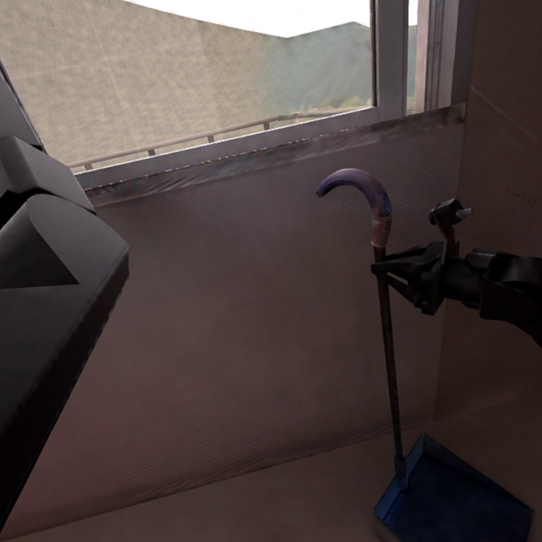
**Find the depth of the spot at pixel x=386, y=226. [mm] Leave out the unit.**
435

**Find the depth of the blue dustpan seen at x=440, y=526. [mm] Leave out the unit.**
688

**Find the depth of the spot at pixel x=122, y=313. [mm] Leave out the unit.**
585

**Find the depth of the spot at pixel x=362, y=353. [mm] Leave out the unit.**
744

